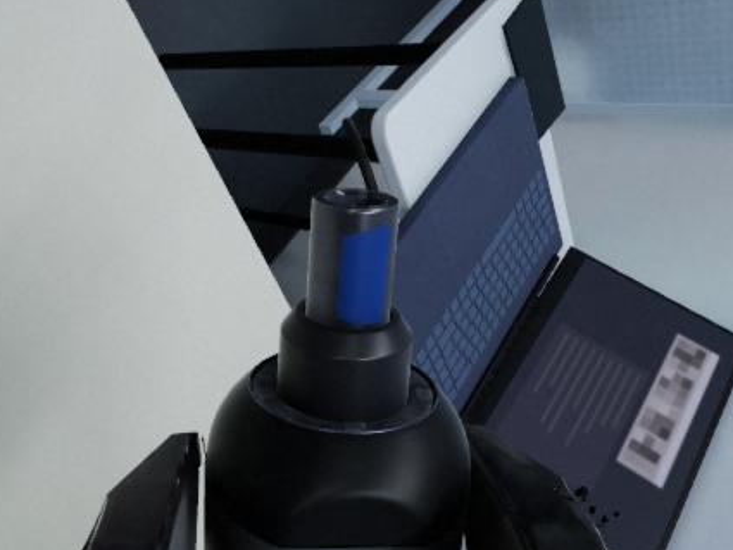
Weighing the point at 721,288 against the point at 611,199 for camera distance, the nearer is the point at 721,288.
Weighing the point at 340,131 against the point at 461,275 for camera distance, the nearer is the point at 461,275.
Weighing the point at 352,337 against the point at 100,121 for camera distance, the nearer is the point at 352,337.
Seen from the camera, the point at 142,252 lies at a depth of 261 millimetres.
